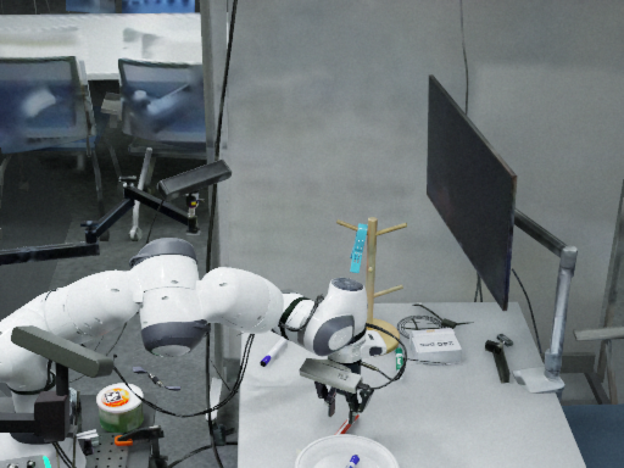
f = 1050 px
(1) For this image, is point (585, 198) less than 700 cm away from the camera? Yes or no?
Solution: yes
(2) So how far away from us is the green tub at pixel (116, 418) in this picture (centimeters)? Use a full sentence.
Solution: The z-distance from the camera to the green tub at pixel (116, 418) is 236 cm.
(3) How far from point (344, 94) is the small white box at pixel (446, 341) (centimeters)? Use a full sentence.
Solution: The 3D distance between the small white box at pixel (446, 341) and point (344, 94) comes to 91 cm.
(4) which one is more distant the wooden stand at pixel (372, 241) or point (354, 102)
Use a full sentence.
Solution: Out of the wooden stand at pixel (372, 241) and point (354, 102), the one further from the camera is point (354, 102).
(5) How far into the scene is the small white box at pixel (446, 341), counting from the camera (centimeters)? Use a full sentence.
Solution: The distance from the camera to the small white box at pixel (446, 341) comes out to 267 cm.
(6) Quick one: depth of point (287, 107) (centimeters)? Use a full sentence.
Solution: From the viewpoint of this photo, point (287, 107) is 321 cm away.
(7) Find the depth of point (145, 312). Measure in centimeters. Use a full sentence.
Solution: The camera sees point (145, 312) at a depth of 187 cm.
